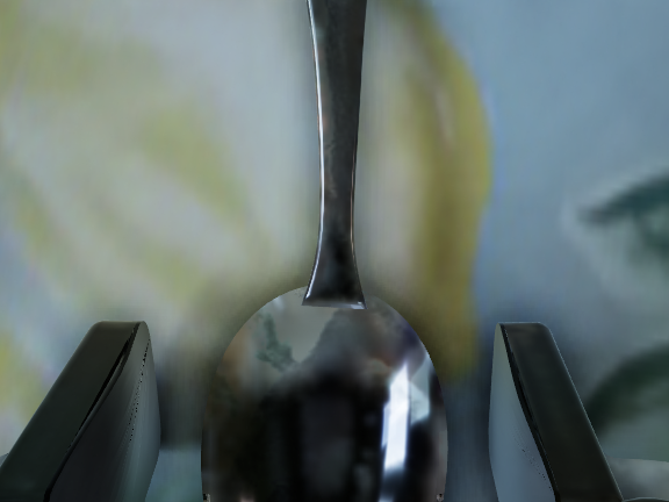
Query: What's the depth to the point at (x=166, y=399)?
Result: The depth is 11.8 cm.
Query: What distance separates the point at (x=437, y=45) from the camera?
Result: About 11.8 cm.
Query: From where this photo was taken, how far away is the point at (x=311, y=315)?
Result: 11.0 cm or so.
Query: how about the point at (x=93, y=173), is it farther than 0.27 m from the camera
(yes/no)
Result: no
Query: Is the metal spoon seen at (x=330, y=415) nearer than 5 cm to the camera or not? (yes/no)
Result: no
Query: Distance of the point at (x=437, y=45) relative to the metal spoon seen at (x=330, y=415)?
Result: Looks like 5.5 cm.
